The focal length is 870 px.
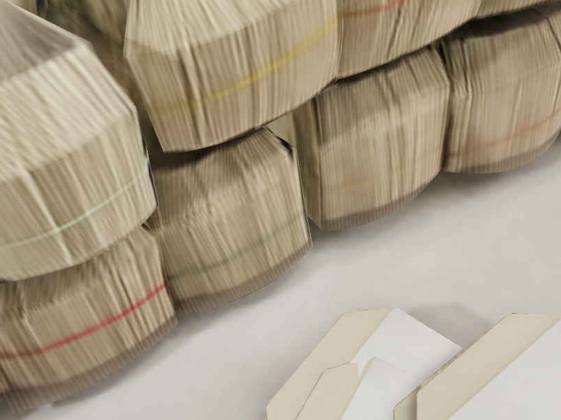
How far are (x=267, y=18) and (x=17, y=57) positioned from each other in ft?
0.325

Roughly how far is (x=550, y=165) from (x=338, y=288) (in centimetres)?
16.2

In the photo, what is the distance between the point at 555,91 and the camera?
0.503m

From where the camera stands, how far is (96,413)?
45.8 cm

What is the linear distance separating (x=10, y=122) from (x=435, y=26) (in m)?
0.221

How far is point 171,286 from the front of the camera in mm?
455

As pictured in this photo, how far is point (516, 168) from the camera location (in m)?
0.550

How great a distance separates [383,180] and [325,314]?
8.2cm

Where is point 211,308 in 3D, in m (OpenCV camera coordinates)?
(-0.039, 0.056, 0.494)

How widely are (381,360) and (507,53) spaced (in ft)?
0.581

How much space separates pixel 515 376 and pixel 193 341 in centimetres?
17.3

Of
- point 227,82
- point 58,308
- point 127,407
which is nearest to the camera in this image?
point 227,82

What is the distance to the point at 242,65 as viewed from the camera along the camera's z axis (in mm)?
366

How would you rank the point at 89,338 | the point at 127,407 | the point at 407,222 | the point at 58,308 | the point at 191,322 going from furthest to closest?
the point at 407,222 → the point at 191,322 → the point at 127,407 → the point at 89,338 → the point at 58,308

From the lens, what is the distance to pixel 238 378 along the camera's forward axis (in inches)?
18.43

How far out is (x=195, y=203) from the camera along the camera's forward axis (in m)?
0.422

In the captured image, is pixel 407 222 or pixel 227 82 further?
pixel 407 222

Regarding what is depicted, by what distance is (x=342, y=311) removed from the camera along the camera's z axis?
0.492 metres

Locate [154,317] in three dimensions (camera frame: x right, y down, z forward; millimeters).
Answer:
(-66, 56, 453)

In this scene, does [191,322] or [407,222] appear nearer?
[191,322]

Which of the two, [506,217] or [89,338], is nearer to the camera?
[89,338]

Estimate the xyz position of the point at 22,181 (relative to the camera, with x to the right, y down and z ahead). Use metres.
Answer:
(-0.092, -0.010, 0.309)

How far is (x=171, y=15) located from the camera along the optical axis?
13.57 inches
